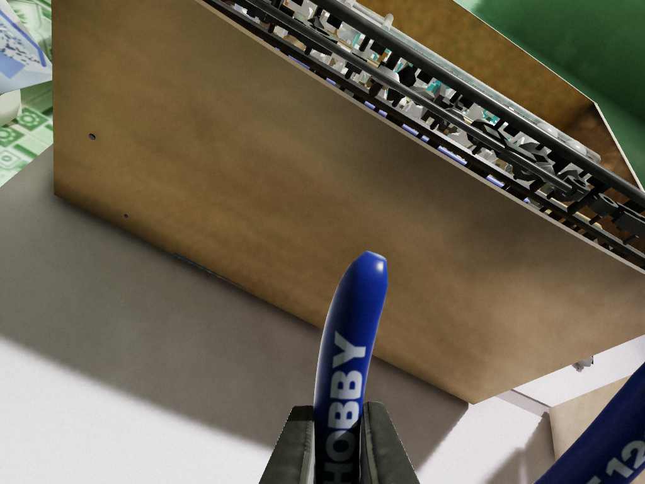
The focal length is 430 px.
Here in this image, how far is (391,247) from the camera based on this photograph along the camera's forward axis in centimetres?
20.7

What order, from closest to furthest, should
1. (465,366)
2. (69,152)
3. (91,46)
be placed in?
(91,46) < (69,152) < (465,366)

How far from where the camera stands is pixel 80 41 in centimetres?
17.8

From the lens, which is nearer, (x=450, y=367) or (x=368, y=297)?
(x=368, y=297)

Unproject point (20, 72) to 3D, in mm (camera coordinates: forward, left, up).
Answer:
(532, 374, 210)

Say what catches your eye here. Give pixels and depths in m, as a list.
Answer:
- blue nippers [341, 406]: 0.086 m
- dark grey runner [528, 167]: 0.159 m

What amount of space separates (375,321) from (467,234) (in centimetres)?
12.0

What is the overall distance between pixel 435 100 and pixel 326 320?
107mm

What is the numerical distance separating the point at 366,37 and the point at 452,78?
0.03 metres

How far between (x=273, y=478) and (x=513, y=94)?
1.157ft

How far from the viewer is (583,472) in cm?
9.2

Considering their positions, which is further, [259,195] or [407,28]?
[407,28]

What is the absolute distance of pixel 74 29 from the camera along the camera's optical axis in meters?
0.17

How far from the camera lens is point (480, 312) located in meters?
0.23

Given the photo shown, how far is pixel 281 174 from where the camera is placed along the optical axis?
19.3 centimetres

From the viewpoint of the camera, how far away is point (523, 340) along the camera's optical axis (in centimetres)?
23.7

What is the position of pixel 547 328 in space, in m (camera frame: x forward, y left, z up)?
(0.225, -0.118, -0.045)

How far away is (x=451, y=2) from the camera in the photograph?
31.5 cm
